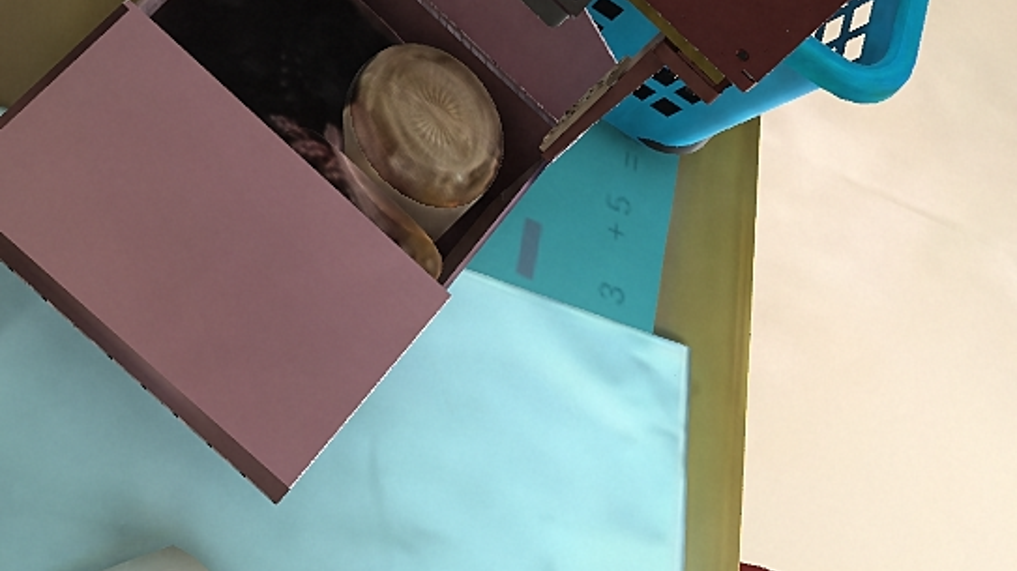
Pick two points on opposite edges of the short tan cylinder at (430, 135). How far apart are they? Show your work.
True span ≈ 6.2 cm
Edge pixels: (362, 67), (485, 190)
Span in the image = sqrt((485 - 362)^2 + (190 - 67)^2) = 174 px
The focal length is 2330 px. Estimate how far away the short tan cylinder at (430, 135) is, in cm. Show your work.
Depth = focal length * true span / span in the image = 2330 * 6.2 / 174 = 83.0 cm
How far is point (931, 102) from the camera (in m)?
2.263
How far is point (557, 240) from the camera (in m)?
0.917
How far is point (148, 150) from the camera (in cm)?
75.9
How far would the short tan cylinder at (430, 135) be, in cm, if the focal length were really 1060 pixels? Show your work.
Depth = focal length * true span / span in the image = 1060 * 6.2 / 174 = 37.8 cm
